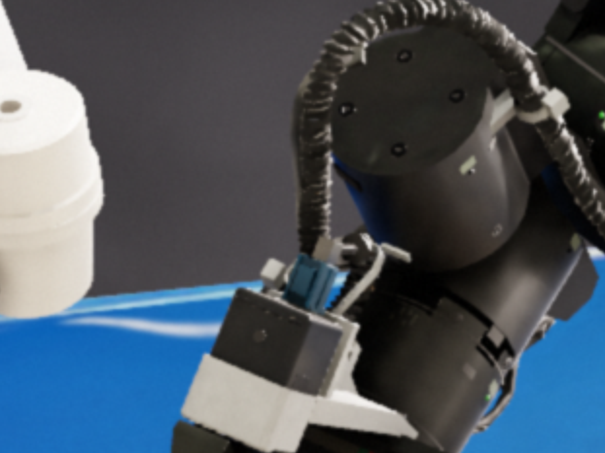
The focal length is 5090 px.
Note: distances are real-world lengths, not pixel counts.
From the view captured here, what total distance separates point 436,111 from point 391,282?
8.0 centimetres

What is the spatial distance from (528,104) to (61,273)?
180 mm

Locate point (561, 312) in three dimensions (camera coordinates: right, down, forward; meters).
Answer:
(0.089, 0.030, 1.760)

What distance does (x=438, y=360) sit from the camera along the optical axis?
1.693 metres

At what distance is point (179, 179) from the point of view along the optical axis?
321.4cm

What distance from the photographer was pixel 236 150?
3240 millimetres

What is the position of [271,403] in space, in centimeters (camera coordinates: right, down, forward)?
(-1.0, 5.6, 160.3)

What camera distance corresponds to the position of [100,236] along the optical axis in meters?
3.166

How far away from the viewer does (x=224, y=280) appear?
3140 millimetres

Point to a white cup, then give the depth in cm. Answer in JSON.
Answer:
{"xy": [30, 162], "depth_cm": 153.3}

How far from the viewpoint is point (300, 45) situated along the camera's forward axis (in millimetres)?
3330

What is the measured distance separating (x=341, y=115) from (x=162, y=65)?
1647mm

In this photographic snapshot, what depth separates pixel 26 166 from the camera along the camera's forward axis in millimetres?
1534

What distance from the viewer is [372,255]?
1.655m
